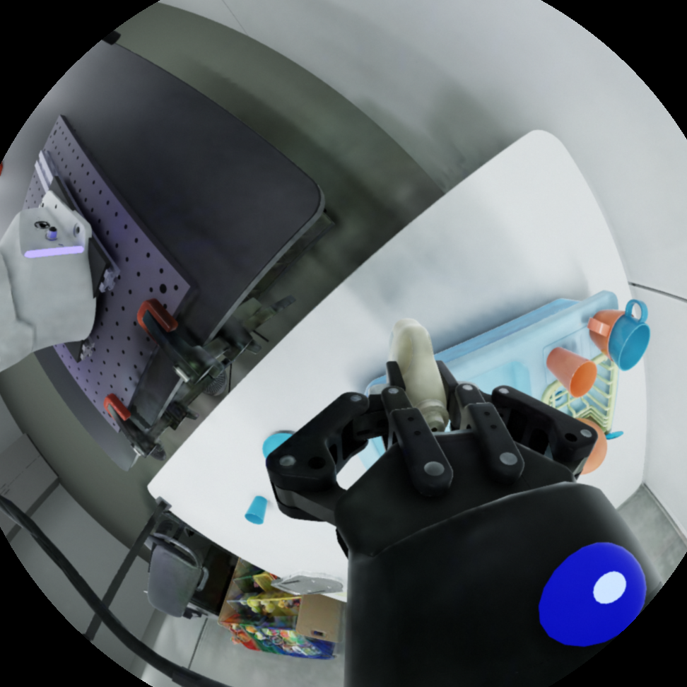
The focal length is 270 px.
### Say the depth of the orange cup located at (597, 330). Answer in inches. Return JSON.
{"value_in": 7.5}

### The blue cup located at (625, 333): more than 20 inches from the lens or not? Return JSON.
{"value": false}

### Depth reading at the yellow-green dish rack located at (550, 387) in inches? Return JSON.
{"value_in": 9.9}

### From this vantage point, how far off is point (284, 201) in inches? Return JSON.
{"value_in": 8.1}

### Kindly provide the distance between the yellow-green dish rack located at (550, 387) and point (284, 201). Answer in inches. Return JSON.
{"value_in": 13.5}

